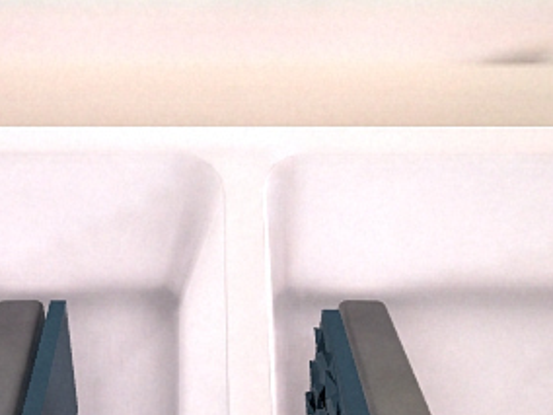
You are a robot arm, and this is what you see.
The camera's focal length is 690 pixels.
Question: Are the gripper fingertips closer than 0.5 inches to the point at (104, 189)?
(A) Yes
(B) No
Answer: (B)

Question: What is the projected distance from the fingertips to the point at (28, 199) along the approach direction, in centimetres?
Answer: 1.3 centimetres.

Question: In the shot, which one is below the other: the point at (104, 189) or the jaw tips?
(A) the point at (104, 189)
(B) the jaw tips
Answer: (B)

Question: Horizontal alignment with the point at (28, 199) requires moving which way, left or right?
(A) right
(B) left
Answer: (B)

